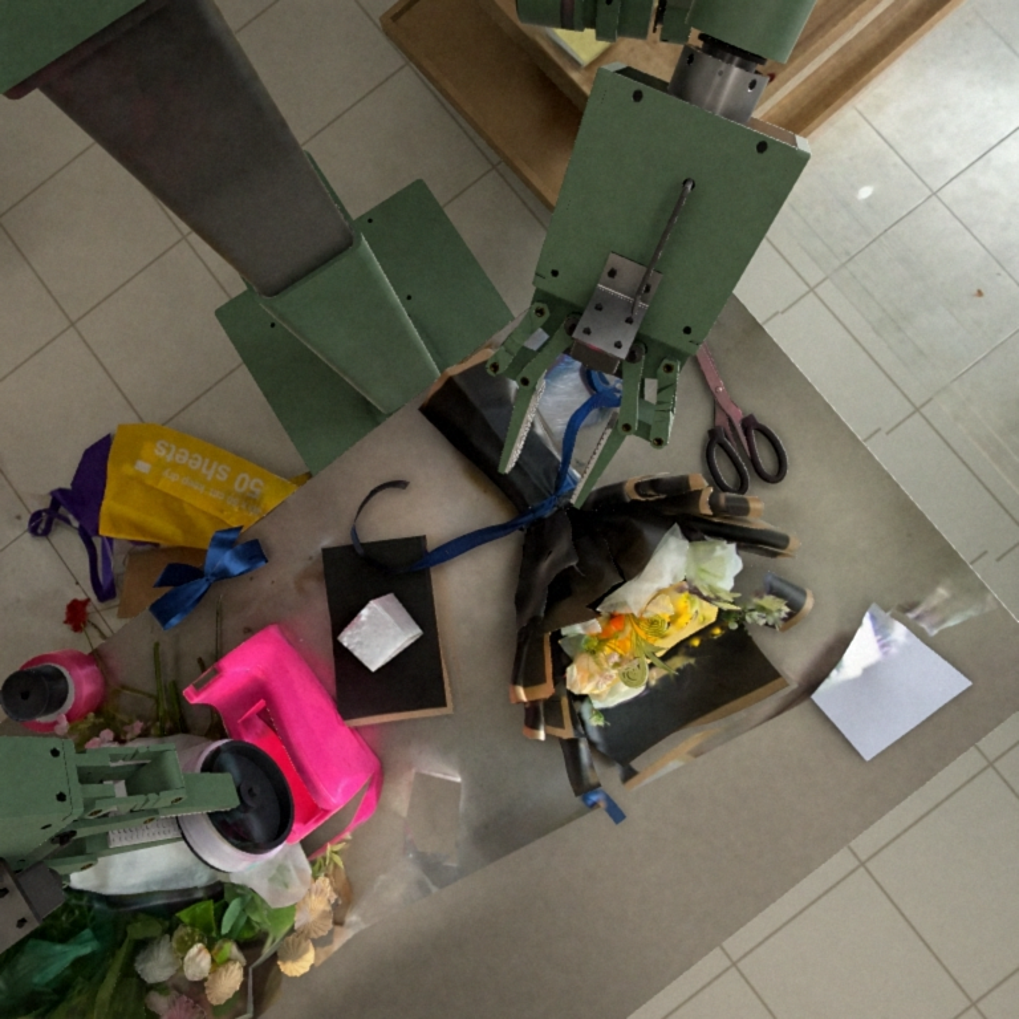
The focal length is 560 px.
Test: the white block width greater than 1 inch?
yep
How do the scissors and the bouquet located at (642, 673) compare, which is closer to the camera?
the bouquet
Can you estimate how wide the white sheet actually is?
4.0 inches
What's the range from the camera to the white sheet?
21.3 inches
